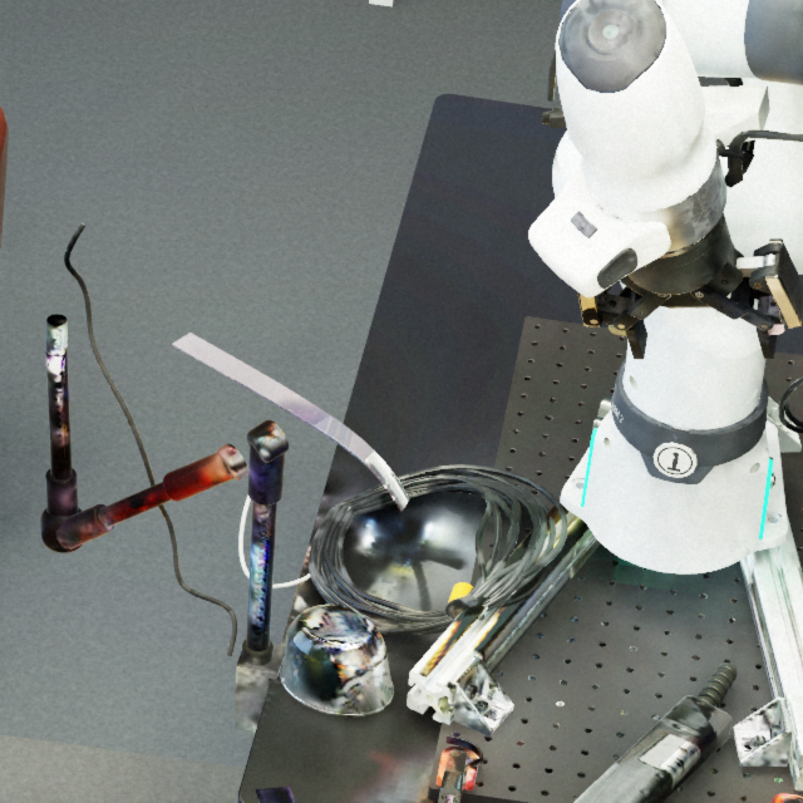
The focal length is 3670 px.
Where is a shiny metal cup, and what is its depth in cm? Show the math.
Pixel: (346, 659)
Opposite edges: (336, 604), (336, 714)
Size in the image = 714 - 604 = 110 px
True size ~ 8.6 cm
Distance = focal length * true size / size in the image = 3670 * 8.6 / 110 = 286.9 cm
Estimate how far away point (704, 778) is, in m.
2.849
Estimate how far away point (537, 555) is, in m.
2.964
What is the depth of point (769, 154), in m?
2.748
